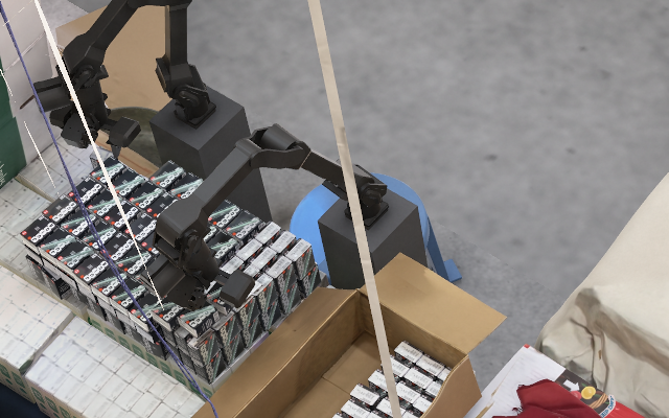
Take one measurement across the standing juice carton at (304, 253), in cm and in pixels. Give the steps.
True span ≈ 5.1 cm
Edges: (293, 265), (312, 246)
Apparent span = √((312 − 293)² + (265 − 246)²) = 27 px
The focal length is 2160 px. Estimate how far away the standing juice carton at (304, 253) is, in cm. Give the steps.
Distance from the camera = focal length × true span / apparent span = 2160 × 5.1 / 27 = 408.0 cm
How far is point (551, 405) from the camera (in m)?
3.952
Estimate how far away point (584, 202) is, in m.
5.370
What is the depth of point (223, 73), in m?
5.751
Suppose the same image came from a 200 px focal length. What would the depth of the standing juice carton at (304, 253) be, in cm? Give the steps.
Distance from the camera = focal length × true span / apparent span = 200 × 5.1 / 27 = 37.8 cm
